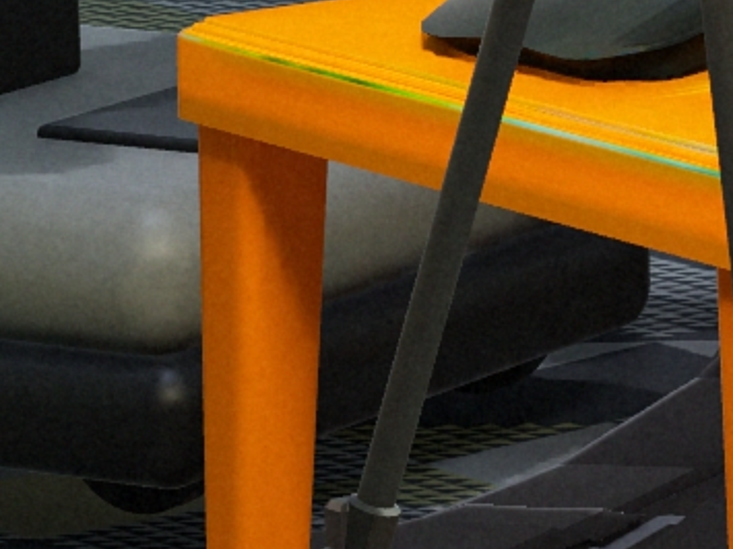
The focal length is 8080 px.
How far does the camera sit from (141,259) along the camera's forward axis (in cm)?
426.9

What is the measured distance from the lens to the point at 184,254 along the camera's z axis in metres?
4.273

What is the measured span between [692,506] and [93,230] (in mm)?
360

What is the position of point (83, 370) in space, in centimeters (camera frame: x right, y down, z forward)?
(-15.0, 5.1, 429.9)

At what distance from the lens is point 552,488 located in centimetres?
441.3

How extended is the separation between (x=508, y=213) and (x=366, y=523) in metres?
1.280

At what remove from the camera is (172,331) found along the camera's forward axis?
4282mm

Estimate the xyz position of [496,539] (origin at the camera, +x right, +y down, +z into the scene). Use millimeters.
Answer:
(69, 140, 4275)

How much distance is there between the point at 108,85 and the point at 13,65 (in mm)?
57

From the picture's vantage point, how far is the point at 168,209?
428.3 centimetres

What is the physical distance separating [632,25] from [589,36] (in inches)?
0.81

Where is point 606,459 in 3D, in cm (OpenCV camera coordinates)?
(13.3, 10.2, 447.9)

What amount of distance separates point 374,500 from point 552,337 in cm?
131.2

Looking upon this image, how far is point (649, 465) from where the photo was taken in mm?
4455

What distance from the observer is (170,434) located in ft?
14.011

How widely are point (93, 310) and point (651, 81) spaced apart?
659 millimetres

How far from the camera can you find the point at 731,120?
310.0 cm

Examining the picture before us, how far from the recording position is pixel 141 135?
4.423m
